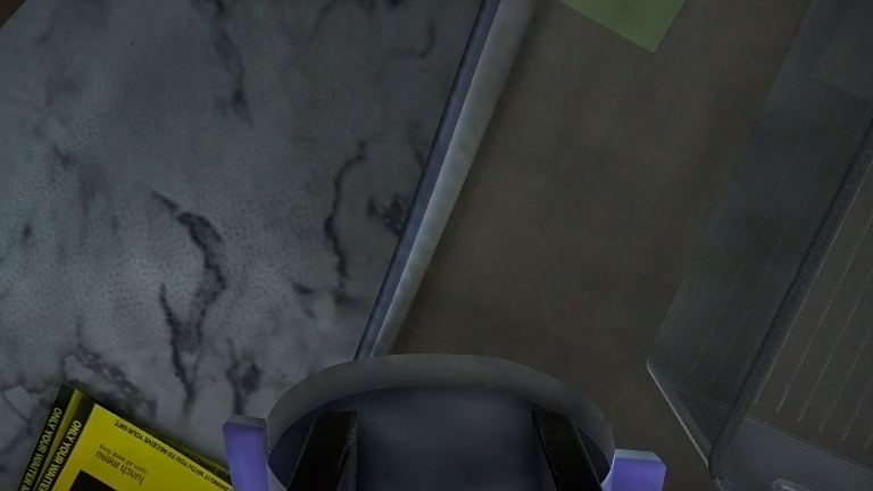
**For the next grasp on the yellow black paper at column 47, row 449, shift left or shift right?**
Left

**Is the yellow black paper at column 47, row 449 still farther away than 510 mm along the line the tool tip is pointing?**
No

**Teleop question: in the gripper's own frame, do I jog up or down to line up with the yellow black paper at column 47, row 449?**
Down

